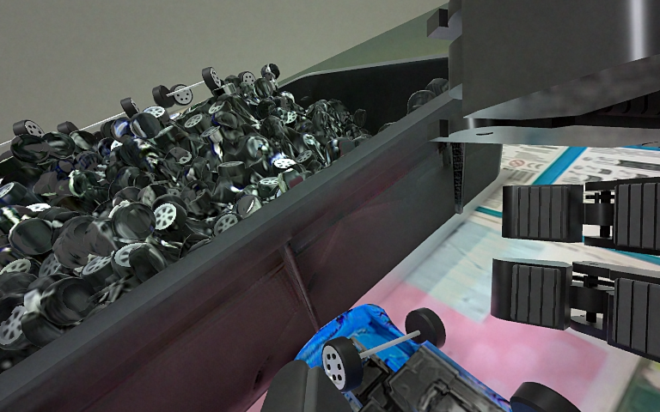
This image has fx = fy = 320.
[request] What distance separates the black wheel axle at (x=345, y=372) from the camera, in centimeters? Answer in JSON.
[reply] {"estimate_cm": 12.1}
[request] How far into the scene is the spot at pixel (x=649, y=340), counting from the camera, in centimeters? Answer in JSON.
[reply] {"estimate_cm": 9.5}
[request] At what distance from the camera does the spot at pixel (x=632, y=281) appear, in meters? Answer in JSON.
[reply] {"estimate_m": 0.100}
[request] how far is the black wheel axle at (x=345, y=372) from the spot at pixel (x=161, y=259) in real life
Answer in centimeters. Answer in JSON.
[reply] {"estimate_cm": 10.2}
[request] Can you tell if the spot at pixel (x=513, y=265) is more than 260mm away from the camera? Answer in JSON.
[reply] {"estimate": false}
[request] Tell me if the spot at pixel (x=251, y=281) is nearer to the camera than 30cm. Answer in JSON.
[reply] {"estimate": true}
